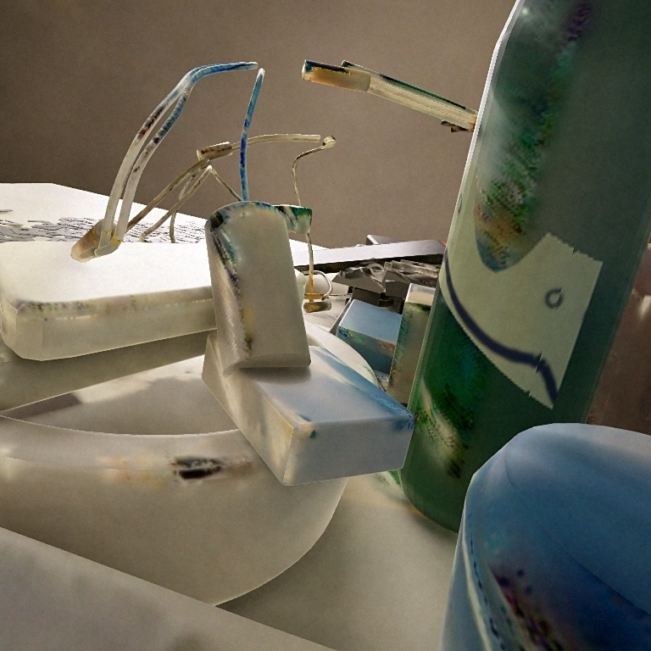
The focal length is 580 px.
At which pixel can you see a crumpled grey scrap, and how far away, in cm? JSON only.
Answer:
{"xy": [369, 283], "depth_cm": 38.7}

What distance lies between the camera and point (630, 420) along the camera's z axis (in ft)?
0.869

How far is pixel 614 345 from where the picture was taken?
1.015ft

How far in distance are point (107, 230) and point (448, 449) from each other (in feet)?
0.397

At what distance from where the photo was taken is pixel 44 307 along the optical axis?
0.117m

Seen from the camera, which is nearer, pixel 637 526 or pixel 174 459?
pixel 637 526

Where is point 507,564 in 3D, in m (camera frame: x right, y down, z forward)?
(0.024, 0.032, 0.077)

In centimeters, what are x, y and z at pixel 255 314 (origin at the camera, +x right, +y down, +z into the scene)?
(-1.6, -0.2, 13.5)

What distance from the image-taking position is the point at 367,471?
0.421ft

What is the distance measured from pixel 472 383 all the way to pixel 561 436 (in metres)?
0.073

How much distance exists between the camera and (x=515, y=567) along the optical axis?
7.5 cm

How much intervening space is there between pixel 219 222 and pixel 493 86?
91 millimetres

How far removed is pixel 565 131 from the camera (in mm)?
153

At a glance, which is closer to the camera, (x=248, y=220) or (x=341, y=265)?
(x=248, y=220)

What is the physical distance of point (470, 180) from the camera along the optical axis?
177 millimetres

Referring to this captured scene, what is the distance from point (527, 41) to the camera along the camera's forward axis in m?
0.157

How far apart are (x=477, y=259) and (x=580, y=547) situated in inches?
4.38

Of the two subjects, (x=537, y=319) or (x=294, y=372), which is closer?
(x=294, y=372)
